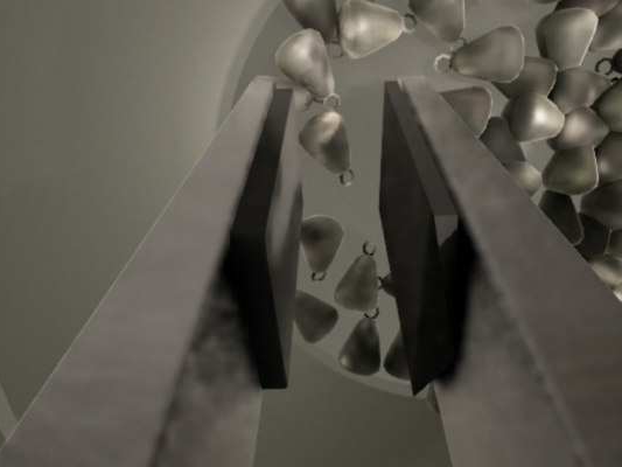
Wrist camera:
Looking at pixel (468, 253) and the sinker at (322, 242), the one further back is the sinker at (322, 242).
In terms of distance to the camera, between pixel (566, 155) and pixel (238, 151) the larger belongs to pixel (566, 155).
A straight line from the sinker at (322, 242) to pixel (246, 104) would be 28 mm long.
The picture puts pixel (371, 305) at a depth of 79 mm.
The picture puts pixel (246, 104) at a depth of 60 mm.
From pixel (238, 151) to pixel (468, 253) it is 27 mm.
